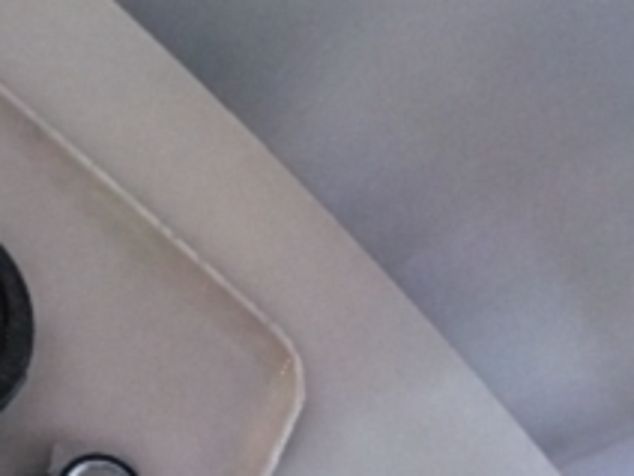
[request] How far is the point at [10, 330] from me, looking through this camera?
[reply] 22.8 cm
[request] What's the camera's distance to the silver star nut at [88, 465]?
[reply] 23.5 cm
[request] Which is the far one, the point at [330, 232] or the point at [384, 462]?
[reply] The point at [330, 232]
[request] Length of the straight line joining the silver star nut at [88, 465] and the point at [88, 372]?
[reply] 4.9 cm
[request] What's the camera depth reading for the point at [76, 196]?
[reply] 31.5 cm
